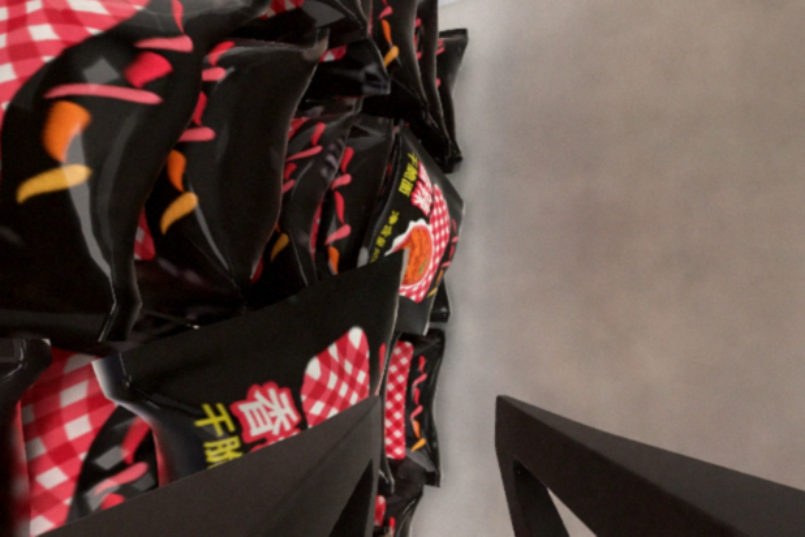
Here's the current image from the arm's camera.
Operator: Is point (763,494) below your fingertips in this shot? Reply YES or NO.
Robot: YES.
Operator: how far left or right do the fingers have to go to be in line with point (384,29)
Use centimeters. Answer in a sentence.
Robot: My estimate is 2.9 cm to the left.
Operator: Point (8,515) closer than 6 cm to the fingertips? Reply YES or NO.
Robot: NO.
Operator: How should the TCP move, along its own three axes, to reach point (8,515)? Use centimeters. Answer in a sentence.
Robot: The gripper should go 12.2 cm to the left, 3.3 cm down and 0.7 cm forward.
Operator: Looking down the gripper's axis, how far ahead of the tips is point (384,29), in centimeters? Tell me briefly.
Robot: Close to 17.2 cm.
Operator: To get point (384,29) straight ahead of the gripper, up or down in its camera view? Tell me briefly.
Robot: Direction: up.
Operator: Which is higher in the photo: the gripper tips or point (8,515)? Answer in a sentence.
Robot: The gripper tips are higher in the photo.
